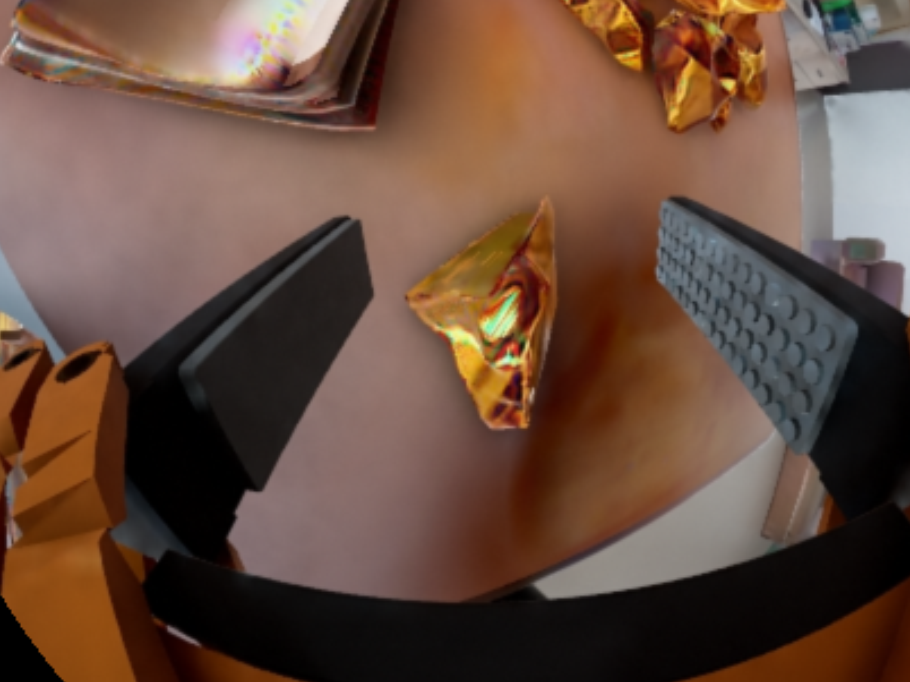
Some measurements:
1. In the end effector frame, what up/down move lines me up with pixel 184,134? Reply in plain English.
To line the gripper up with pixel 184,134 in its own frame, it must move 3.7 centimetres up.
2. Distance from the end of the fingers to pixel 743,98, please. Reply in plain English.
Measured from the fingertips, pixel 743,98 is 32.0 centimetres away.
3. Still short of pixel 184,134 after the jaws advance 6 centimetres straight ahead? Reply YES or NO.
NO
